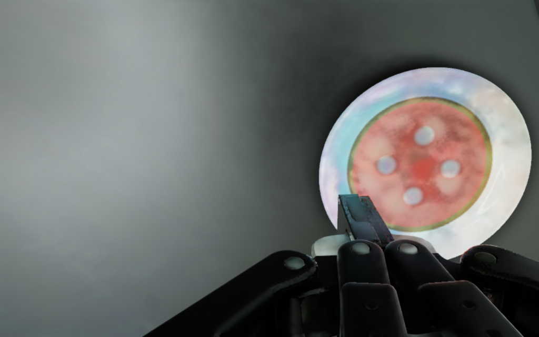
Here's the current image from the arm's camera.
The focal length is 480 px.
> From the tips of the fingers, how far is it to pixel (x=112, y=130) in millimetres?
106
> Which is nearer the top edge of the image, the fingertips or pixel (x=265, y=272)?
the fingertips
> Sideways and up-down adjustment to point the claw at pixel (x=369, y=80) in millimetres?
right 12, up 43
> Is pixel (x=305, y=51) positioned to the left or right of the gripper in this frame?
left
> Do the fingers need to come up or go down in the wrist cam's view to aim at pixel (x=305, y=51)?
up
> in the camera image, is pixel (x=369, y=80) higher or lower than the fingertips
higher
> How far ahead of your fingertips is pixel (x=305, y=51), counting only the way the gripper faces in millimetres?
41
